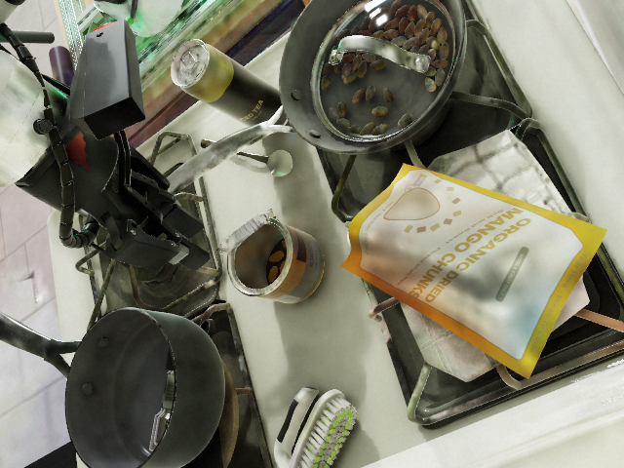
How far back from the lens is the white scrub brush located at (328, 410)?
Approximately 654 millimetres.
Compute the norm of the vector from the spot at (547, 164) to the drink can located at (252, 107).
Approximately 323 millimetres.
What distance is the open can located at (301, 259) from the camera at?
Approximately 691 millimetres.
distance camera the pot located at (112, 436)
Approximately 732 millimetres.
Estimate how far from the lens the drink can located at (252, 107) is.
Approximately 753 millimetres.
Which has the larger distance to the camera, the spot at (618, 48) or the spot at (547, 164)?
The spot at (618, 48).
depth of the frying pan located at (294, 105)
Approximately 714 millimetres.
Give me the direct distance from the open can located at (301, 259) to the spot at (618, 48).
Approximately 444 millimetres.
